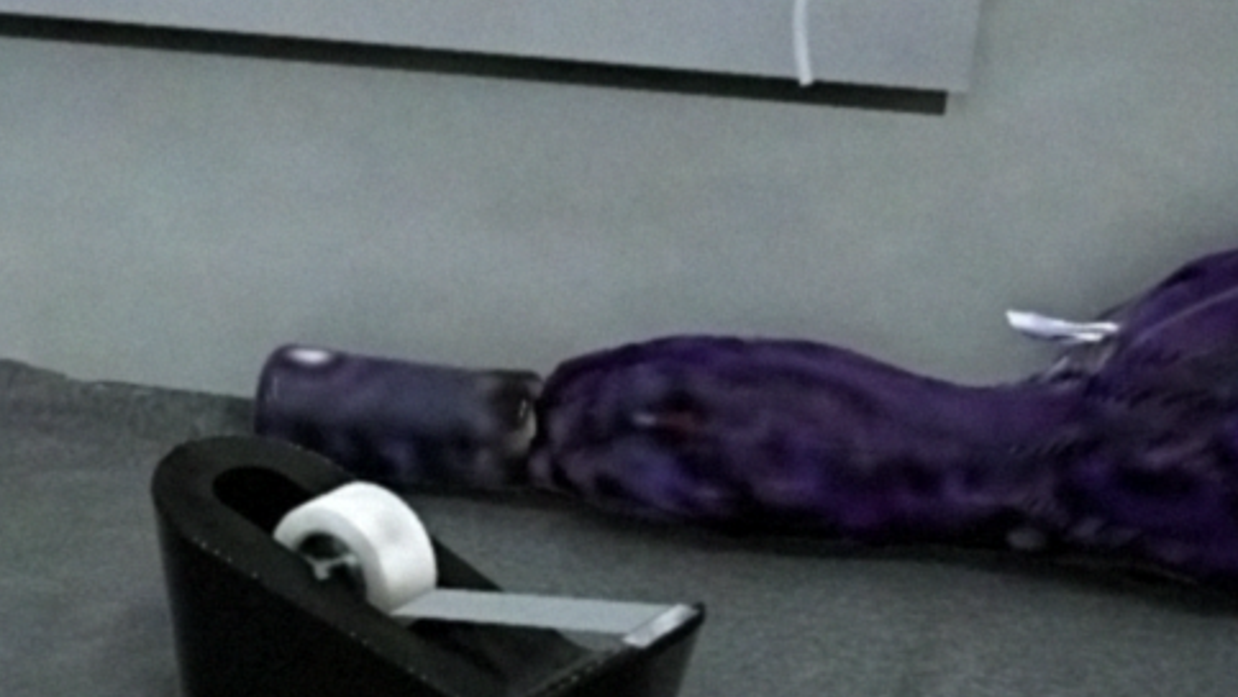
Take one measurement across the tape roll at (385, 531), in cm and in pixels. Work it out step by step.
True size ~ 4.0 cm
Edge pixels: (302, 506), (435, 580)
Size in pixels = sqrt((435 - 302)**2 + (580 - 506)**2) = 152 px
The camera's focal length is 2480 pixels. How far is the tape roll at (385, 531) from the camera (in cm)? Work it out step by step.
Depth = focal length * true size / size in pixels = 2480 * 4.0 / 152 = 65.3 cm
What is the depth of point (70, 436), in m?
0.835
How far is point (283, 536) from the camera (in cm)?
64.9
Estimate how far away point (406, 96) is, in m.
0.823
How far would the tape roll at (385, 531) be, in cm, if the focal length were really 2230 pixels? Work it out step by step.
Depth = focal length * true size / size in pixels = 2230 * 4.0 / 152 = 58.7 cm
